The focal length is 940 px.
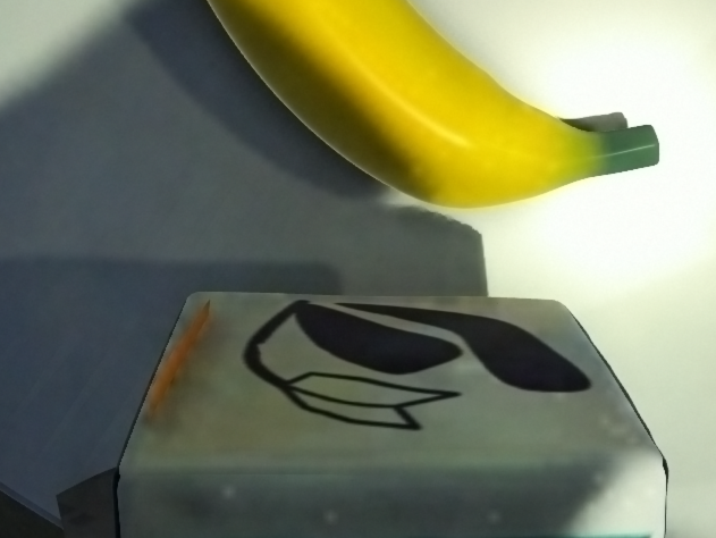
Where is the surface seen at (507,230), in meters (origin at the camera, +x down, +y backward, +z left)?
(-0.010, -0.244, -0.039)

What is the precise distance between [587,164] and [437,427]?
104 millimetres

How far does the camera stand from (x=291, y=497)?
0.126 m

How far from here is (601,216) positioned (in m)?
0.242

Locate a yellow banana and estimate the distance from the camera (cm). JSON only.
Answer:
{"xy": [417, 132], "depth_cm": 20.4}

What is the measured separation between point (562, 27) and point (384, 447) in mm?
140

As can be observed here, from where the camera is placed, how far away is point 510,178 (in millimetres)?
211

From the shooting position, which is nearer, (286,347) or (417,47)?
(286,347)

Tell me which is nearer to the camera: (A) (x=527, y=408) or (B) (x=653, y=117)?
(A) (x=527, y=408)

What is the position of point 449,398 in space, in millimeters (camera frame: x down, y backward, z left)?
(20, -143, -14)

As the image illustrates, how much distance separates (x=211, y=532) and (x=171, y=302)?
5.15 inches

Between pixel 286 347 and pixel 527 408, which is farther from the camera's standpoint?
pixel 286 347

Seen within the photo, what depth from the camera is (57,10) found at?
235mm

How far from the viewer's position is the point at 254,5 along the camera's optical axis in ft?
0.656

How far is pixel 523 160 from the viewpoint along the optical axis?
0.688 ft

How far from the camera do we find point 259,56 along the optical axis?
208 mm

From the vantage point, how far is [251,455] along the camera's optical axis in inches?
5.09

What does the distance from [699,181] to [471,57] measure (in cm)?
6.7
